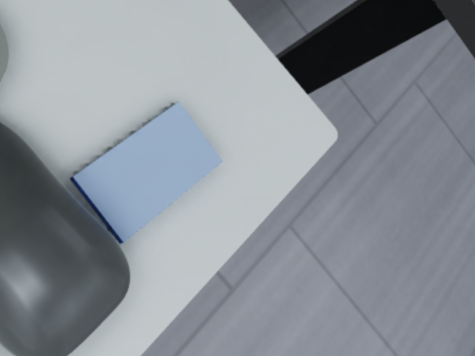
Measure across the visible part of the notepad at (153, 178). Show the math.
Real size ≈ 3.8 cm
Edge pixels: (124, 139), (171, 202)
Size in the image = √((171 - 124)² + (202 - 139)²) = 79 px
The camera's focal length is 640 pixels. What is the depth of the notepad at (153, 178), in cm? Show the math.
Distance = focal length · real size / size in the image = 640 · 3.8 / 79 = 30.8 cm
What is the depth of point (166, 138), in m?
0.318
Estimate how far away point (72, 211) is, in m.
0.262
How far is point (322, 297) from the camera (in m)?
1.212
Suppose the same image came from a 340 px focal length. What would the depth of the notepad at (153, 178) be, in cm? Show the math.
Distance = focal length · real size / size in the image = 340 · 3.8 / 79 = 16.4 cm
